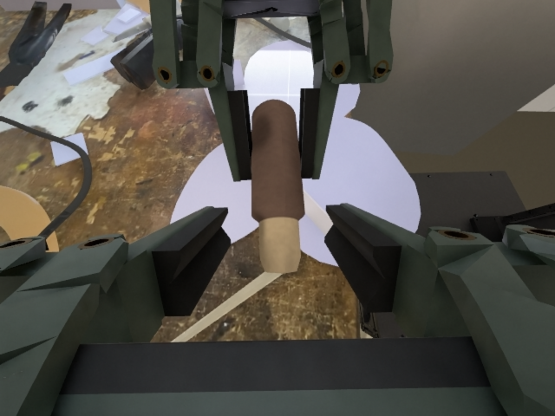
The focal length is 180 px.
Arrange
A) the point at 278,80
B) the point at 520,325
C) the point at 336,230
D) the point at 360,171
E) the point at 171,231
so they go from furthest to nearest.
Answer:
the point at 278,80 > the point at 360,171 > the point at 336,230 > the point at 171,231 > the point at 520,325

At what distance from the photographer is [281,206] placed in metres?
0.100

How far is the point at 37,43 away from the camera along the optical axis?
1.235 feet

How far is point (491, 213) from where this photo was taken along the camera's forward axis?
61.9 centimetres

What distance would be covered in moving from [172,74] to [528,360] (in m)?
0.122

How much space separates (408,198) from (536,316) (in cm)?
29.3

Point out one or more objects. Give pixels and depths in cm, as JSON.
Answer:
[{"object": "white rectangular strip", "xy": [94, 70], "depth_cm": 37.7}, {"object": "small white square", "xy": [62, 152], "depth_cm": 30.4}, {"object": "thick black cable", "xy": [52, 228], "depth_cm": 24.6}, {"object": "brown cylinder", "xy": [270, 157], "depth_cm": 11.1}]

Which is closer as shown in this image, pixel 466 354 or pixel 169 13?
pixel 466 354

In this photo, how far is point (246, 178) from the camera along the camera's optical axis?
0.118 m

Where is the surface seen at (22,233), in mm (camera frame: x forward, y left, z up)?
(251, 352, -35)

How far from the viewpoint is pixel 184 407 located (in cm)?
1.6

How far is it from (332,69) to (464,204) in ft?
2.738

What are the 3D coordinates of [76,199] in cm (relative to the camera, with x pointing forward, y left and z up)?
(26.3, 29.0, 1.2)

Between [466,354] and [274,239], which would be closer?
[466,354]

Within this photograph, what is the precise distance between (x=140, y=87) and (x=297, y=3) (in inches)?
16.24

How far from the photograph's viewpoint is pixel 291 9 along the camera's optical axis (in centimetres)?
8.5

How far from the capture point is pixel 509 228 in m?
0.043

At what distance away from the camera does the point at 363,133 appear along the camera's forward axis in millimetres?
305
